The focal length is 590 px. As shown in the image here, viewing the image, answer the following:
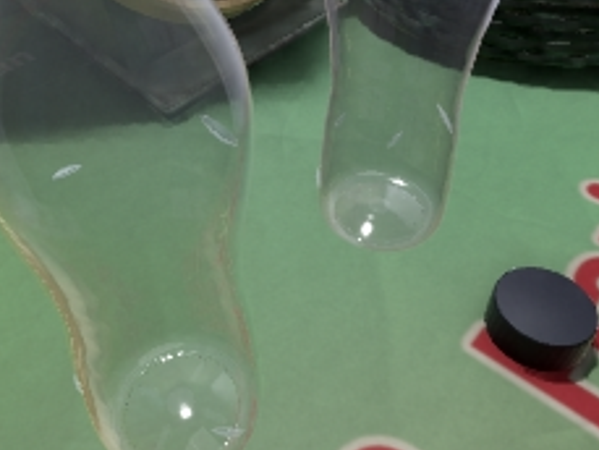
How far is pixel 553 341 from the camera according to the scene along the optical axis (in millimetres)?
241

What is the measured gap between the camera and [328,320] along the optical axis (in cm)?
26.5

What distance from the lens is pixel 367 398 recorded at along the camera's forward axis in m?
0.24

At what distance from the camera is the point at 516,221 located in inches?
12.15

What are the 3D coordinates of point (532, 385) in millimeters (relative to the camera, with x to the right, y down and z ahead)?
(88, 60, 248)

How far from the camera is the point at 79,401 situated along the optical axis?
0.24m

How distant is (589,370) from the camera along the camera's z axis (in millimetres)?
253

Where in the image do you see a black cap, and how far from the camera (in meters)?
[555,320], 0.247 meters

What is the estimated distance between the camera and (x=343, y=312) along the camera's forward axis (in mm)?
268

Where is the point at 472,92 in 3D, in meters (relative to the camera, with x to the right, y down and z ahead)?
(0.109, -0.088, 0.387)

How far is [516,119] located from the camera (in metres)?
0.37

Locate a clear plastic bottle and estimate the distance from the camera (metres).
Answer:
(391, 92), 0.225 metres
